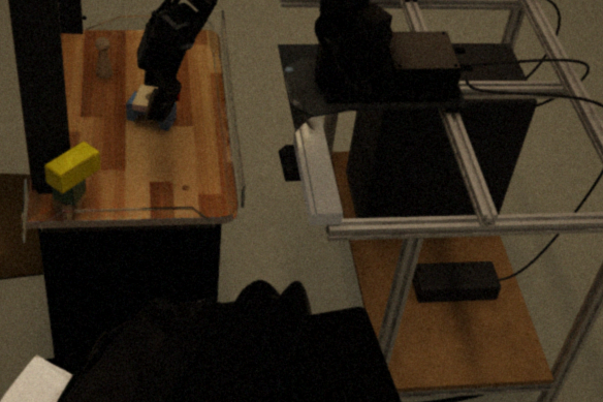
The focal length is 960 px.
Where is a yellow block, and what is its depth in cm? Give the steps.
Location: (86, 163)
Endpoints: (47, 183), (98, 150)
Size in pixels = √((98 − 47)² + (183 − 150)²) = 61 px
True size ≈ 6.9 cm
Distance from the camera = focal length × true size ÷ size in pixels = 960 × 6.9 ÷ 61 = 108.6 cm
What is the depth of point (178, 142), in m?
1.267
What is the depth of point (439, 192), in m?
1.639
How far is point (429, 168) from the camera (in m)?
1.595
